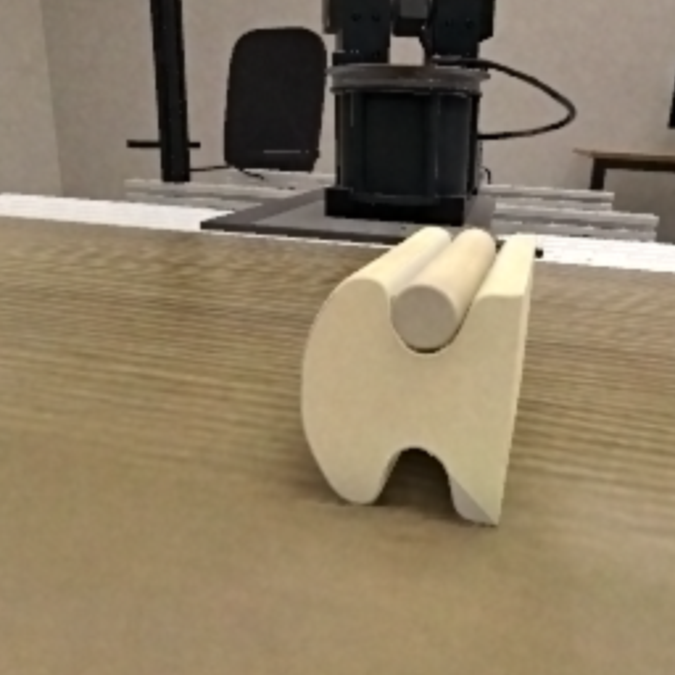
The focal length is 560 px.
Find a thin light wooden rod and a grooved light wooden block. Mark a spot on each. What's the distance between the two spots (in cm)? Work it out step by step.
Thin light wooden rod: pixel (446, 275), depth ≈ 7.7 cm
Grooved light wooden block: pixel (344, 354), depth ≈ 7.8 cm
Offset across the image ≈ 1.8 cm
Depth offset = 7.8 - 7.7 = 0.1 cm
Total distance = √(offset across the image² + depth offset²) = √(1.8² + 0.1²) = 1.8 cm
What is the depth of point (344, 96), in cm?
33.9
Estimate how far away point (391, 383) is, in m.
0.08
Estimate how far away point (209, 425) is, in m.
0.10
